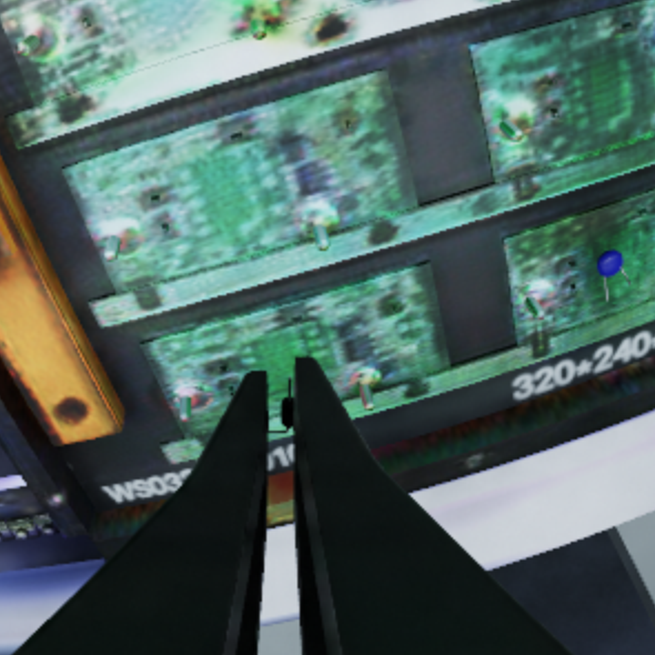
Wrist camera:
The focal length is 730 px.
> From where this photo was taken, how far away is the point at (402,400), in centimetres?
18.0 centimetres
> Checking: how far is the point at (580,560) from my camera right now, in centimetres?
45.2 centimetres
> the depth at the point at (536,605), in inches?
17.2 inches
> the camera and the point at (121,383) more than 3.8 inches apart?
yes
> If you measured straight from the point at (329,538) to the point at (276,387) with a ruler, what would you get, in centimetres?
10.8 centimetres
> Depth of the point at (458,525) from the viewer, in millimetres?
206 millimetres
